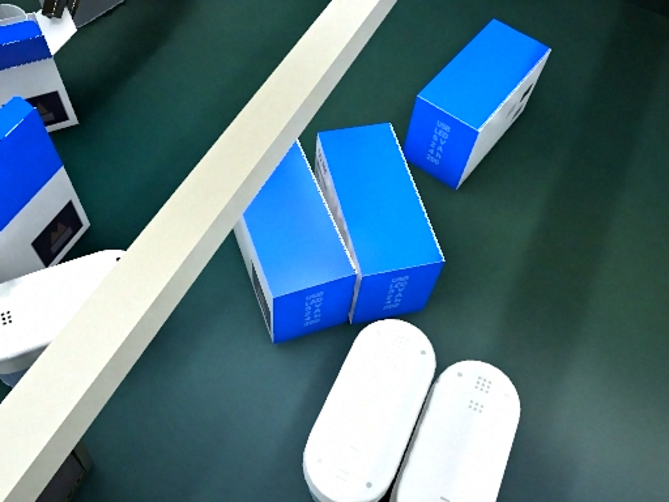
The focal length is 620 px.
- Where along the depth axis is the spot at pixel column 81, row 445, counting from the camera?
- 20.9 inches
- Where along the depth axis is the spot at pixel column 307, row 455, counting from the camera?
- 20.9 inches
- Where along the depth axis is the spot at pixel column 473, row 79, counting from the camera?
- 29.8 inches
